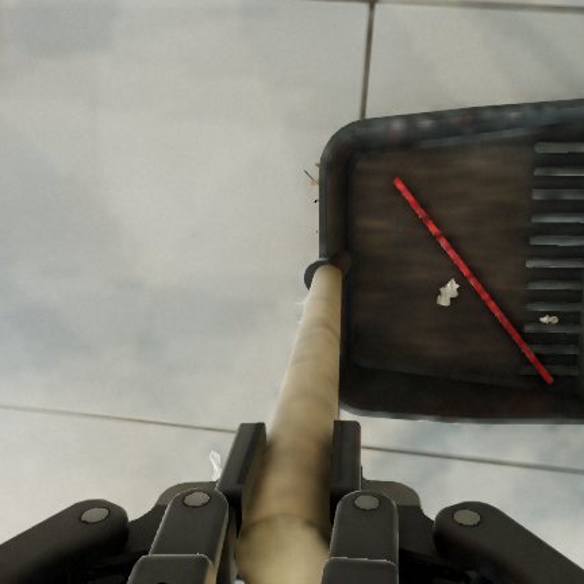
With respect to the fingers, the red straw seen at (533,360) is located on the right.
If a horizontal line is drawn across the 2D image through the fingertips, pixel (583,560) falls below it.
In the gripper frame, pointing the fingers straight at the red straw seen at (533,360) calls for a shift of 16.8 centimetres right and 8.4 centimetres down.
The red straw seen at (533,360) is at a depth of 50.0 centimetres.
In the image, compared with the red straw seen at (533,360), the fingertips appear lower.
